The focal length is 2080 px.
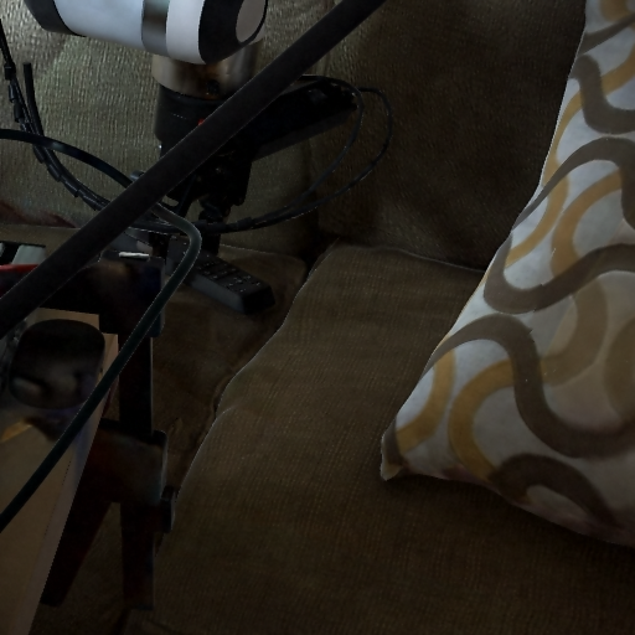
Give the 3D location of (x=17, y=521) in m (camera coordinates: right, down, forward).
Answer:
(-0.151, 0.103, 1.048)

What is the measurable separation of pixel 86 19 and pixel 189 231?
538mm

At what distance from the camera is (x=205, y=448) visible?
1572mm

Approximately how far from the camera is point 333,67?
1845mm

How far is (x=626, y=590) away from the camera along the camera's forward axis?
1427 millimetres

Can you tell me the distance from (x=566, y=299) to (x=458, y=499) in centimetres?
17.7

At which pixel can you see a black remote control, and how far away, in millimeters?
[201, 279], 1778 millimeters

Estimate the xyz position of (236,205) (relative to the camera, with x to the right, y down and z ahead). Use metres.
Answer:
(-0.071, -0.098, 1.818)

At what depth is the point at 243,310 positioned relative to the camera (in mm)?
1760

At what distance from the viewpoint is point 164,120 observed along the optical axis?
171.3 centimetres

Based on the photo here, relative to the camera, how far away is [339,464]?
1537 millimetres

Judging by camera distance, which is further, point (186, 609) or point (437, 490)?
point (437, 490)

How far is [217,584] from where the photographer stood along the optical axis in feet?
4.62

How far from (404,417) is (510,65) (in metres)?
0.41

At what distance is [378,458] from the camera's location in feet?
5.09

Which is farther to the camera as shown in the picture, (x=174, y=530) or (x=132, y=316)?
(x=174, y=530)

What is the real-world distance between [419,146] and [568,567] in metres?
0.49

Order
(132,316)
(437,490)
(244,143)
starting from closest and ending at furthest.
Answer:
(132,316), (437,490), (244,143)
